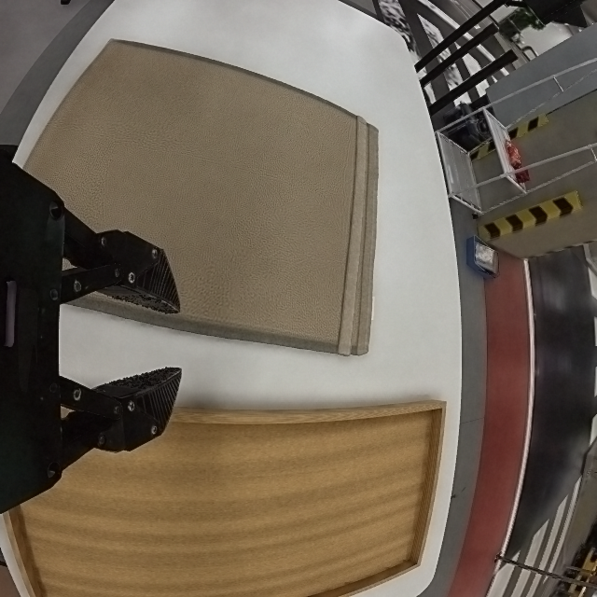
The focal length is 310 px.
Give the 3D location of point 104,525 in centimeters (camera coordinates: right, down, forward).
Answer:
(-17.5, 20.5, 18.5)

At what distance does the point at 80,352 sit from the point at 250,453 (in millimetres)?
177

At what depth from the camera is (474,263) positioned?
1702 mm

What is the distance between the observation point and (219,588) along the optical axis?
0.697 feet

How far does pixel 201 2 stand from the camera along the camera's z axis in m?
0.315

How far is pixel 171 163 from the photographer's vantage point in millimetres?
267

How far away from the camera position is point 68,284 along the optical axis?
0.082 m

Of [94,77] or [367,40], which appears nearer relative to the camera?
[94,77]

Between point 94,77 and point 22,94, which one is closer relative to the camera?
point 94,77

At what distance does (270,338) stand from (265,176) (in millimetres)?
169

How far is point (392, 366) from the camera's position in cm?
34.9

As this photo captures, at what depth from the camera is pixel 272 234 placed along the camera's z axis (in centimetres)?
30.3

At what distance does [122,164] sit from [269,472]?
1.079 feet

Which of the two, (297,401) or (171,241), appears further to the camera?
(297,401)

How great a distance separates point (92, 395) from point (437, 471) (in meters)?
0.401

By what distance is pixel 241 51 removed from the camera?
0.329 m

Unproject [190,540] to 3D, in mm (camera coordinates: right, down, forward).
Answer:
(-102, 229, 215)
